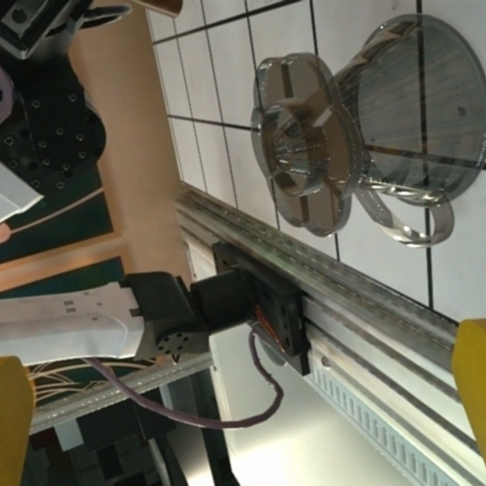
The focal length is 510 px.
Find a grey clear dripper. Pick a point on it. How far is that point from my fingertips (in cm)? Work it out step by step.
Where the fingertips would meet: at (232, 356), depth ≈ 9.9 cm
Grey clear dripper: at (421, 93), depth ≈ 24.6 cm
Forward = object depth − fingertip depth = 24.6 − 9.9 = 14.7 cm
Right of the fingertips ≈ 10.1 cm
Down from the fingertips ≈ -9.3 cm
Distance = √(forward² + right² + down²) = √(14.7² + 10.1² + (-9.3)²) = 20.1 cm
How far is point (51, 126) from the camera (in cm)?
30.8
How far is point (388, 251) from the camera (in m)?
0.350
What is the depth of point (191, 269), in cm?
90.1
